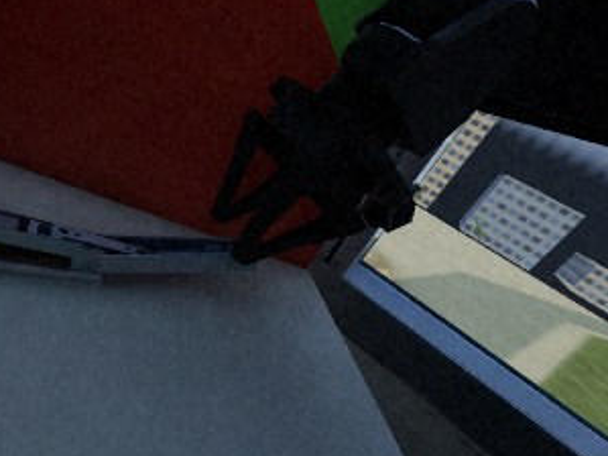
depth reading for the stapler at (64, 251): 17 centimetres
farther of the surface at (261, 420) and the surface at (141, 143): the surface at (141, 143)
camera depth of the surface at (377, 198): 29 centimetres
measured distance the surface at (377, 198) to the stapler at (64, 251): 22 centimetres
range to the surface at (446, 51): 19 centimetres
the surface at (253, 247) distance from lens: 21 centimetres
